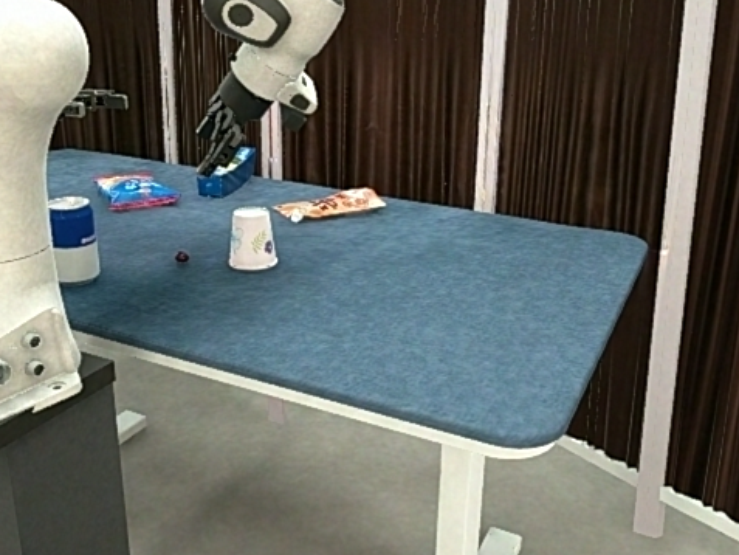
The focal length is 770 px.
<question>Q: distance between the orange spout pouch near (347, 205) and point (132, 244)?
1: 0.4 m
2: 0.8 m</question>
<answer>1</answer>
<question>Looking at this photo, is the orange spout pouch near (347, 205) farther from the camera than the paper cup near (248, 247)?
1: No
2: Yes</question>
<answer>2</answer>
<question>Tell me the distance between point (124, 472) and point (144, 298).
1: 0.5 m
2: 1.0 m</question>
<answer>2</answer>
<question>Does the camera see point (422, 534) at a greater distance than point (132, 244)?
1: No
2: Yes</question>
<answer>2</answer>
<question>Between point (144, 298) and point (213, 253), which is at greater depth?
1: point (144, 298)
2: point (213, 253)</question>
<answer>2</answer>
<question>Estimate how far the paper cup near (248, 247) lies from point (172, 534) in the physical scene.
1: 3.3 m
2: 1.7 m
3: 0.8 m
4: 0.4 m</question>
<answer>3</answer>
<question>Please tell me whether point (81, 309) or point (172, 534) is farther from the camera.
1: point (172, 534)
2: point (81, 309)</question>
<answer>1</answer>
